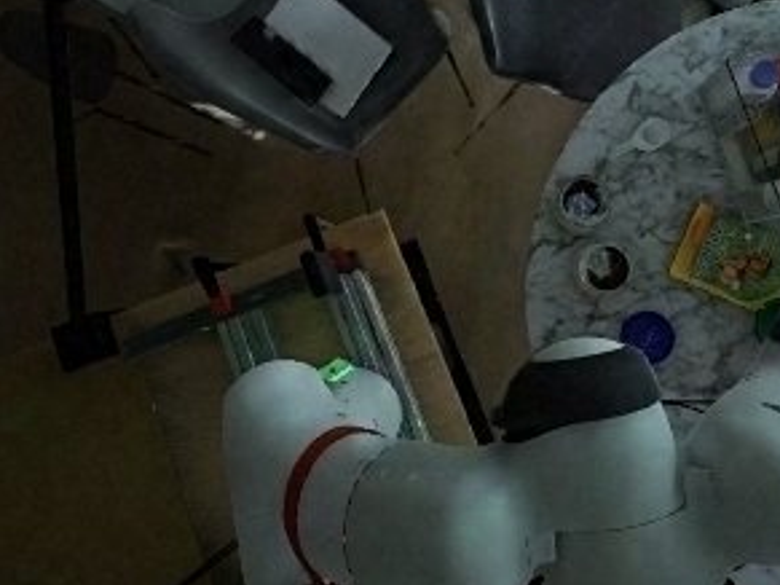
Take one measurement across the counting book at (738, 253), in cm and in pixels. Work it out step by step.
Actual size ≈ 12.7 cm
Edges: (721, 297), (751, 225)
Size in pixels = √((751 - 721)² + (297 - 225)²) = 78 px
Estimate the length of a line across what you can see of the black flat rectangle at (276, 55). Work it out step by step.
Actual size ≈ 24.8 cm
Edges: (241, 26), (324, 96)
Size in pixels = √((324 - 241)² + (96 - 26)²) = 109 px
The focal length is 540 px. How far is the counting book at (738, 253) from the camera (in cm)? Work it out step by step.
Distance from the camera = focal length × actual size / size in pixels = 540 × 12.7 / 78 = 87.9 cm
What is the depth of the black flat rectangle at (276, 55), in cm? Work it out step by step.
Distance from the camera = focal length × actual size / size in pixels = 540 × 24.8 / 109 = 122.9 cm
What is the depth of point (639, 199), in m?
0.910
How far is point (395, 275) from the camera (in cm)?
93.7
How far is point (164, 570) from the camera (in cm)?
89.4
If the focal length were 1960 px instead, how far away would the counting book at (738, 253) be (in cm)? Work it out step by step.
Distance from the camera = focal length × actual size / size in pixels = 1960 × 12.7 / 78 = 319.1 cm
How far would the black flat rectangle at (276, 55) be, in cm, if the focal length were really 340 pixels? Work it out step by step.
Distance from the camera = focal length × actual size / size in pixels = 340 × 24.8 / 109 = 77.4 cm
